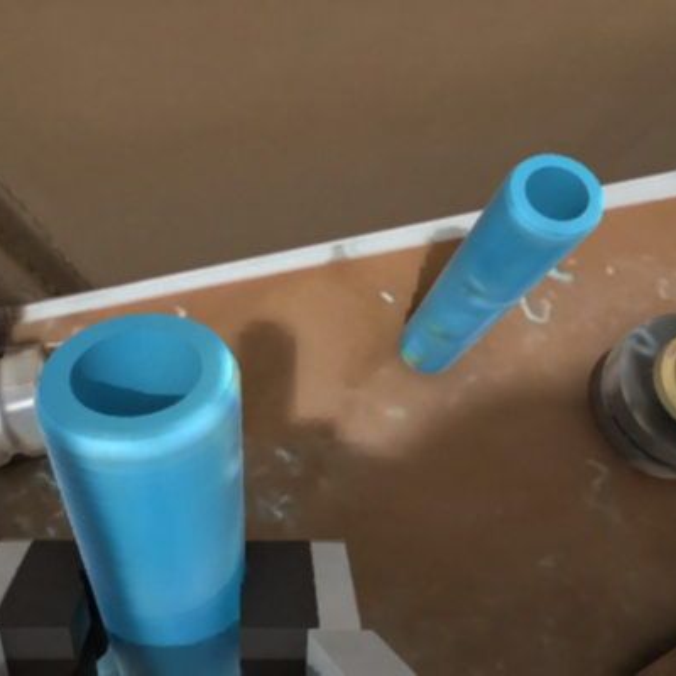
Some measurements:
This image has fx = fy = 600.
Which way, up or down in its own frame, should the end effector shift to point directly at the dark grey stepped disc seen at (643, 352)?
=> down
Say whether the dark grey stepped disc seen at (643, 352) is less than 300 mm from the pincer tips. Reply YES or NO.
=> YES
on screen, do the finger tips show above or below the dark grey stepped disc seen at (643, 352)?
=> below
